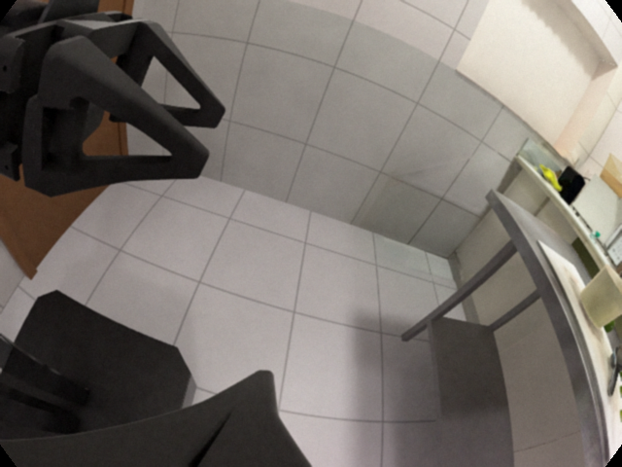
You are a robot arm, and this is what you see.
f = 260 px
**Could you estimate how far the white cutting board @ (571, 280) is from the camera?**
roughly 0.437 meters

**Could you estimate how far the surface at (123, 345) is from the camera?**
roughly 0.550 meters

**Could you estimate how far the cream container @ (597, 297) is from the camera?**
roughly 0.326 meters

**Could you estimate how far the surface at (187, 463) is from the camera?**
roughly 0.020 meters

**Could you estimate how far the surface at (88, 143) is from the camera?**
roughly 0.907 meters

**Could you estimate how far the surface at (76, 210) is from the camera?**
roughly 0.960 meters

